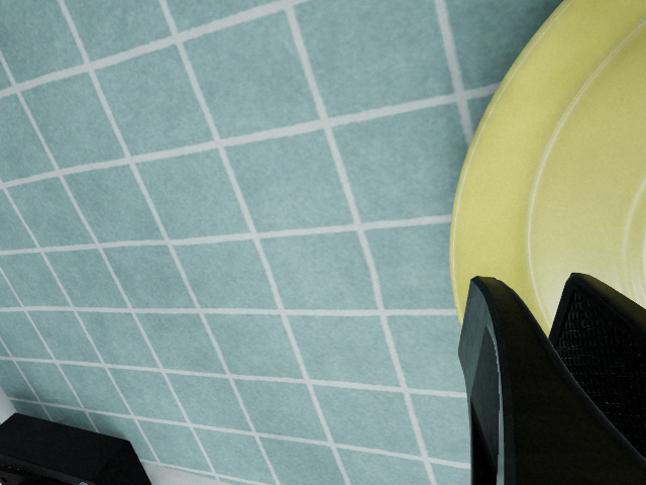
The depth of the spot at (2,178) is 29.8 cm.
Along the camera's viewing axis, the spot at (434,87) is 17.6 cm out.
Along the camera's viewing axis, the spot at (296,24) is 18.6 cm out.
